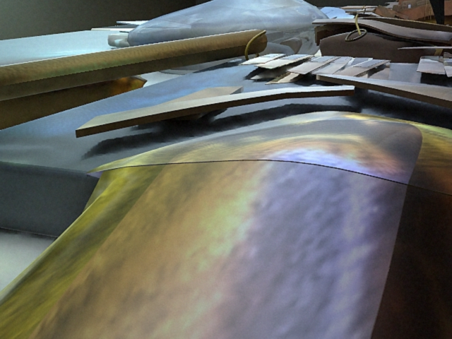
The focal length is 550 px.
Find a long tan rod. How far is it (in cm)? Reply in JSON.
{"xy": [90, 72], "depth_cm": 35.3}
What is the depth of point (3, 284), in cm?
16.8
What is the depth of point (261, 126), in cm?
22.1
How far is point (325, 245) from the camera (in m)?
0.122
